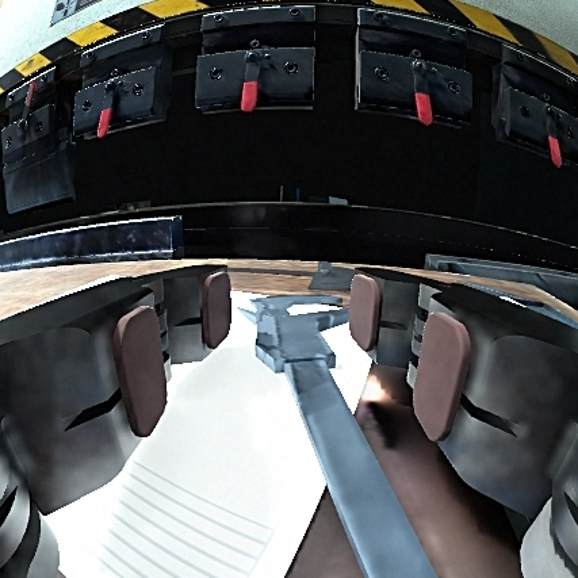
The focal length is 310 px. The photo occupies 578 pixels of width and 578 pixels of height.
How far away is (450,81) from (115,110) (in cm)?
45.8

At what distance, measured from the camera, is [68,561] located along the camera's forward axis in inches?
1.67

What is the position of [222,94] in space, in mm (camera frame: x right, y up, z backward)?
(-86, 257, -343)

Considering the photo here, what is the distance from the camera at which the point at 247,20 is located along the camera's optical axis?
308 millimetres

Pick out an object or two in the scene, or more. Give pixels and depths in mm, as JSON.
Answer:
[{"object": "vernier caliper", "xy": [363, 508], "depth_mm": 64}]

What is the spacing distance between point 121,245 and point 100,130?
0.590ft

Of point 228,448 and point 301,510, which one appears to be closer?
point 301,510

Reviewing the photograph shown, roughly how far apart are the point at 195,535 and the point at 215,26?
505mm

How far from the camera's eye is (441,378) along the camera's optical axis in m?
0.061

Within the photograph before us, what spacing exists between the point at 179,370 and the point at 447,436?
121 millimetres

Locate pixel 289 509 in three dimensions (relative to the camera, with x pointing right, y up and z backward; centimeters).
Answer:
(0.0, -6.1, -7.0)

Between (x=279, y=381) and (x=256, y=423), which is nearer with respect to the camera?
(x=256, y=423)

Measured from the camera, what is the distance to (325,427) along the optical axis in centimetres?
9.6

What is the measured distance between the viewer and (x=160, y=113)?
379mm

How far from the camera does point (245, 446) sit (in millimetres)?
94

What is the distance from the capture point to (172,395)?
119 mm

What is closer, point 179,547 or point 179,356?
point 179,547

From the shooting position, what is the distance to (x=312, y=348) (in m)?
0.147
